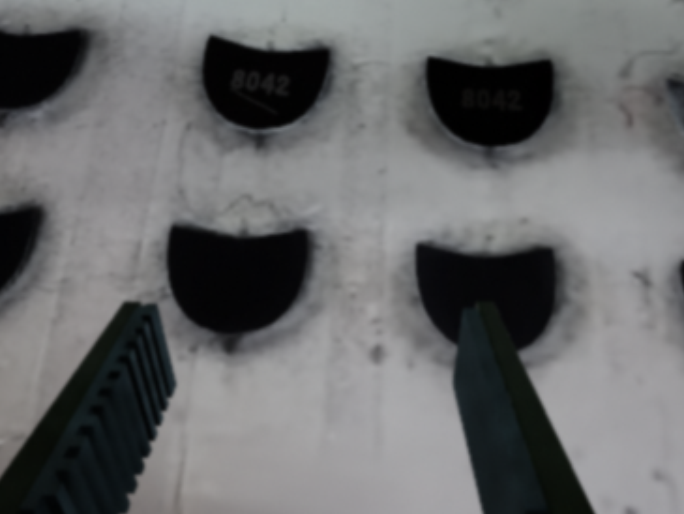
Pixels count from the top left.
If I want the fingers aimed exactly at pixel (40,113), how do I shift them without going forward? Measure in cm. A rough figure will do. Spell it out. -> left twelve centimetres and up two centimetres
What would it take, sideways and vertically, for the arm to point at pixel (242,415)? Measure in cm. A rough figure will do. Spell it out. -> left three centimetres and down seven centimetres
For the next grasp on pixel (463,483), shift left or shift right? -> right
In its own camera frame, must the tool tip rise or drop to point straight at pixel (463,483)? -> down
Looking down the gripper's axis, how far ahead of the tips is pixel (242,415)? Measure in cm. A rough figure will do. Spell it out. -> four centimetres
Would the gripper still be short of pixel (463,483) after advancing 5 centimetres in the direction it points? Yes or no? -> no
